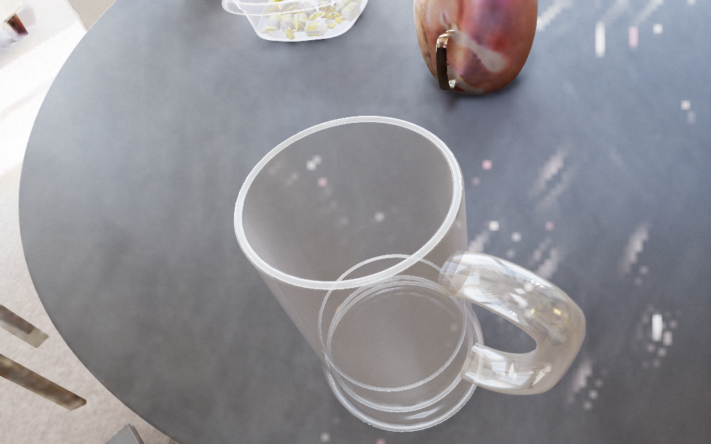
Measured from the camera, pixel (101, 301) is 0.38 m away.
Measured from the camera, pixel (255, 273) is 0.36 m away.
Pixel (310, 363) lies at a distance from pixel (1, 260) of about 1.65 m.
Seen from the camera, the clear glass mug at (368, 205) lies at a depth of 0.26 m.
